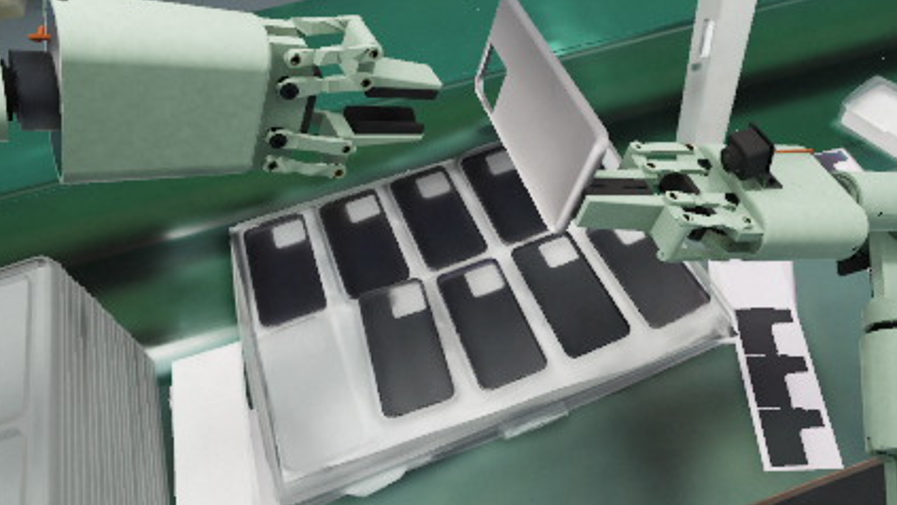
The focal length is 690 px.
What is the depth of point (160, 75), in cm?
33.1
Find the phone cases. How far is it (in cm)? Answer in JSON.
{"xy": [539, 119], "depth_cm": 44.2}
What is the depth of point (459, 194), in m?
0.918
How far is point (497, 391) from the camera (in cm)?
73.7
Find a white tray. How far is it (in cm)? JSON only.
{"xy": [321, 459], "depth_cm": 70.9}
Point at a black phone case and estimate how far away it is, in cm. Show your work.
Location: (357, 242)
Edges: (333, 254), (393, 231)
Size in pixels = sqrt((393 - 333)^2 + (254 - 231)^2) = 64 px
Real size: about 8.1 cm
Distance = focal length * real size / size in pixels = 690 * 8.1 / 64 = 87.3 cm
